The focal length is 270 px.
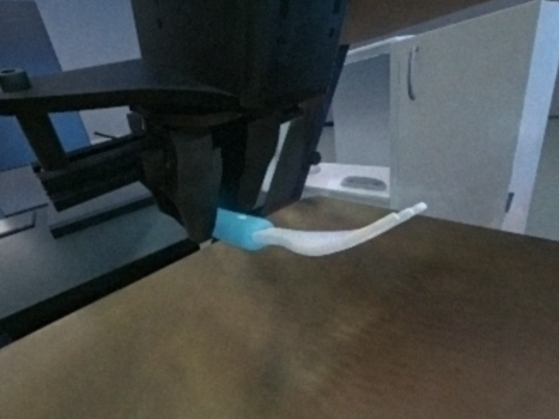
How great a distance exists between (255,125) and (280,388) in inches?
3.28

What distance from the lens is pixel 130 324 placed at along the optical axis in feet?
0.380

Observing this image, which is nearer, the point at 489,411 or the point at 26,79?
the point at 26,79

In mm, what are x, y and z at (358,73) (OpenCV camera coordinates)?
(273, -519, 1090)

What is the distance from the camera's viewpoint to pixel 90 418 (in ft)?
0.259

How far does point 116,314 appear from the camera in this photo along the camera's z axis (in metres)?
0.123

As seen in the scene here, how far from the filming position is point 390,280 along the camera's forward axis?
12.8 cm

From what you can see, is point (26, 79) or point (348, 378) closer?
point (26, 79)

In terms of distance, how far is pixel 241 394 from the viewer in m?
0.084

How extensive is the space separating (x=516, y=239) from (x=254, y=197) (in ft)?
0.418

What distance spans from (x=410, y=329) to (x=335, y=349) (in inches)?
1.08

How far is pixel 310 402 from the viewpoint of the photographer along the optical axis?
0.081 meters

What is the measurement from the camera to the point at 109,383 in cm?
9.0

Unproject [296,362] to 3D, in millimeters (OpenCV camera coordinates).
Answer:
(3, 52, 93)

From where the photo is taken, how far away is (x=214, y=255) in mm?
165

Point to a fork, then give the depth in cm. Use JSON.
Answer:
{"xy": [237, 229], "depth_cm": 9.3}

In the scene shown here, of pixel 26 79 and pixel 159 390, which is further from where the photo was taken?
pixel 159 390

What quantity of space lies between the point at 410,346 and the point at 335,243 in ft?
0.195
